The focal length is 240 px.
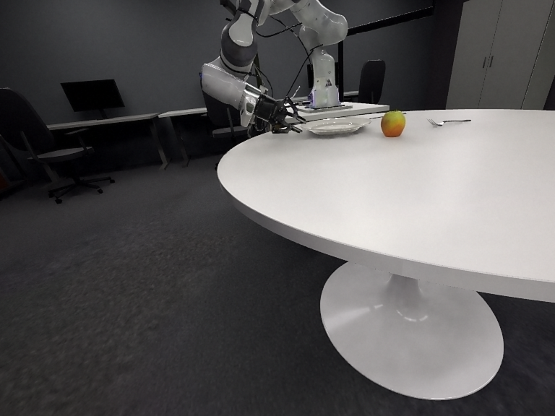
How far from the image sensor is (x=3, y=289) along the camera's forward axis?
5.176 ft

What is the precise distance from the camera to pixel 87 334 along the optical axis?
1167mm

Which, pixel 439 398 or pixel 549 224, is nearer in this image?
pixel 549 224

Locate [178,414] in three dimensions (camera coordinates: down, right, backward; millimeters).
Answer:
(659, -301, -801)

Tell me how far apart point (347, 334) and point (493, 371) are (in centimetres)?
47.8

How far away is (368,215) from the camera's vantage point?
0.30 meters

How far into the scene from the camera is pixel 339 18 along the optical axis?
102.8 centimetres

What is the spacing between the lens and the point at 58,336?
3.878 feet

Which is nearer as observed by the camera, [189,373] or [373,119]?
[189,373]

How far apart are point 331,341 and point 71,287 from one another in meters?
1.48

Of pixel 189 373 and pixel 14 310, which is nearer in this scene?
pixel 189 373

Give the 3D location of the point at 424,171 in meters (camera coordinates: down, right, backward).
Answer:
(-0.067, 0.276, -0.406)

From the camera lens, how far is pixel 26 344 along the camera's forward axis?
3.857ft

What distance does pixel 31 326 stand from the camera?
1.27 m

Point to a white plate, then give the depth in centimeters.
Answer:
[321,127], 90.2 centimeters

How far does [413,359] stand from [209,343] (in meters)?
0.78

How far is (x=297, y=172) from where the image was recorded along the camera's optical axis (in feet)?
1.60

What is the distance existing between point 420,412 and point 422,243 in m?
0.77
